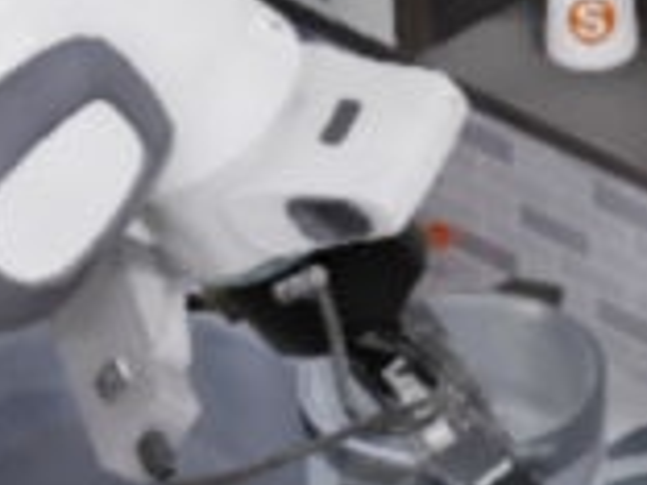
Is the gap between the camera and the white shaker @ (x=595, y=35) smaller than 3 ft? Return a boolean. false
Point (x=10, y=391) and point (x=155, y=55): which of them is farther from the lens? point (x=10, y=391)
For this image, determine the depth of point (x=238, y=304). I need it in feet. 5.7 ft
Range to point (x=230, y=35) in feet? 5.5 ft
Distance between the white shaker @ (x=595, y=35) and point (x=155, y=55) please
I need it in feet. 0.7 ft
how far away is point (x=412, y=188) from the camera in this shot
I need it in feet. 5.5 ft
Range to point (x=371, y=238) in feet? 5.5 ft
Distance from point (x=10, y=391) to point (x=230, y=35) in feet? 1.5 ft
